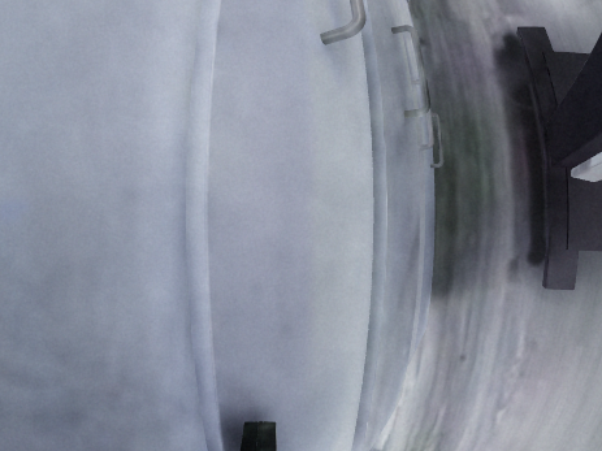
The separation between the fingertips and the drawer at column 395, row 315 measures seven inches.
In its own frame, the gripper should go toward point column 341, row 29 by two inches right and seven inches up.
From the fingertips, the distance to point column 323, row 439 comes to three inches.
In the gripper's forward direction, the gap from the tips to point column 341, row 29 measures three inches.
